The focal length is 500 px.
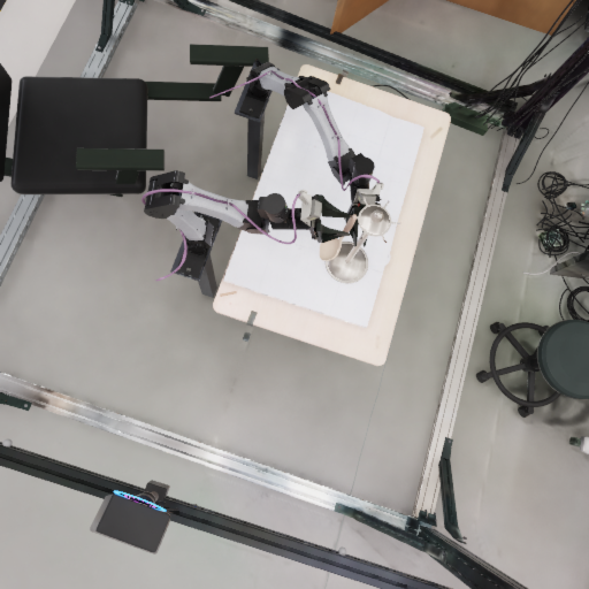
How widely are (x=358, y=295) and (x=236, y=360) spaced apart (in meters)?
0.784

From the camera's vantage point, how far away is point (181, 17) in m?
2.576

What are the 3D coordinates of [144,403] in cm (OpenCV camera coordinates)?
(-64.4, 46.6, 212.4)

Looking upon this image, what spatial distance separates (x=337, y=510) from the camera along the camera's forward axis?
206.0 cm

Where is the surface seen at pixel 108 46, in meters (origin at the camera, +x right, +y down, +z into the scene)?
(-0.924, -1.233, 2.463)

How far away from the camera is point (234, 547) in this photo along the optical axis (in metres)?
2.028

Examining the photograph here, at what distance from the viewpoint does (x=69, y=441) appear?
206.2 centimetres

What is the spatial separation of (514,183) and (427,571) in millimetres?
1876

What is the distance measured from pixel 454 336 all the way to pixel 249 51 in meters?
1.502

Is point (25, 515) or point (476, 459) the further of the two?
point (476, 459)

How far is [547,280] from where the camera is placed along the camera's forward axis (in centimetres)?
242.8

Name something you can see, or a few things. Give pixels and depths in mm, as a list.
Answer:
- black stool [560, 346]: 1878 mm
- steel utensil stand [350, 261]: 1631 mm

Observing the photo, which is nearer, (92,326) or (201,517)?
(201,517)

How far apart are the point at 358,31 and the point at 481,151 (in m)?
0.921

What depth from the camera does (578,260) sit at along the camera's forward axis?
2.231m

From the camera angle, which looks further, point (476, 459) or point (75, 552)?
point (476, 459)

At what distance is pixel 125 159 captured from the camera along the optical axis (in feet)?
5.499

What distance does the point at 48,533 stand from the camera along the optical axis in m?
1.978
